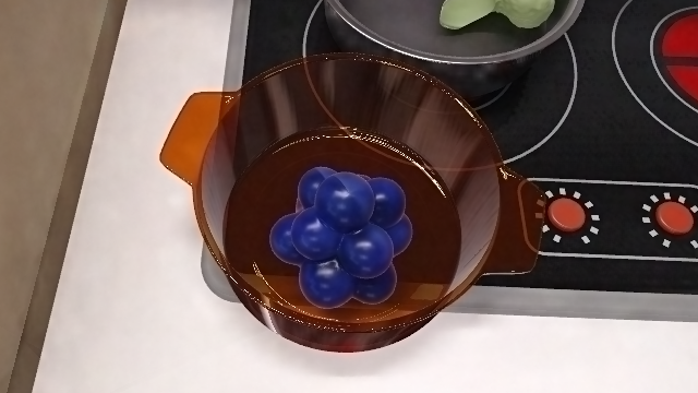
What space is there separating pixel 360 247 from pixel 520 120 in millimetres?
93

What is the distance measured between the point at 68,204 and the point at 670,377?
0.681 feet

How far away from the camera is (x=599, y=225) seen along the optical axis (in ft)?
0.652

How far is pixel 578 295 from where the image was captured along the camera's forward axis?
7.33 inches

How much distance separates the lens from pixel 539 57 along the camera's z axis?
0.759 feet

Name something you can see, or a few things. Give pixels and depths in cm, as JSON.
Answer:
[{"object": "blue toy grapes", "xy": [321, 234], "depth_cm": 15.9}]

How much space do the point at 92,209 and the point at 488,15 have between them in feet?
0.559

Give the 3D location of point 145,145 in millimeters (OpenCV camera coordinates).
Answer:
(-74, -18, 204)

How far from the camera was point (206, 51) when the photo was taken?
8.88 inches

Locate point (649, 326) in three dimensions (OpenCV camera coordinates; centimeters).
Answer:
(9.5, 4.2, 18.8)

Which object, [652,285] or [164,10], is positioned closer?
[652,285]

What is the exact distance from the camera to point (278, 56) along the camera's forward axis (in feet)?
0.728

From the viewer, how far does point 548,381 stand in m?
0.177

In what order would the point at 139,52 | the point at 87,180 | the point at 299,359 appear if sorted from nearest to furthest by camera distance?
the point at 299,359 → the point at 87,180 → the point at 139,52

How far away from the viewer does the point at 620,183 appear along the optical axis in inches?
8.15

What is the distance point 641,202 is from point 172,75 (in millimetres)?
177

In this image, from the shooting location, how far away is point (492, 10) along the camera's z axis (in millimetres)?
224

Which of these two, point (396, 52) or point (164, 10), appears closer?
point (396, 52)
